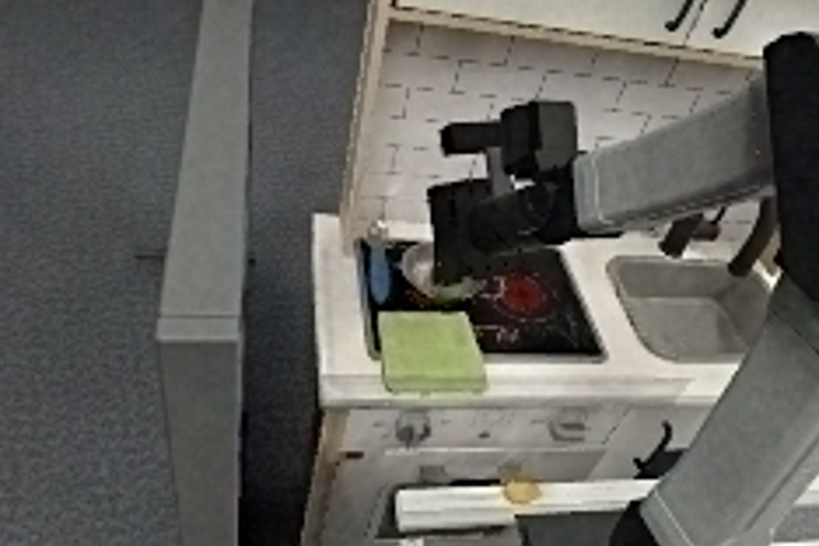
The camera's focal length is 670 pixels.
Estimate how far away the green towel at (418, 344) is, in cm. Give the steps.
True size ≈ 10.0 cm
Edges: (382, 344), (475, 344)
Size in pixels = 475 - 382 = 93 px
Depth = focal length * true size / size in pixels = 670 * 10.0 / 93 = 72.0 cm
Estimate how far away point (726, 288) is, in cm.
96.7
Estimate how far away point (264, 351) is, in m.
1.488
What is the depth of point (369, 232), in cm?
82.7
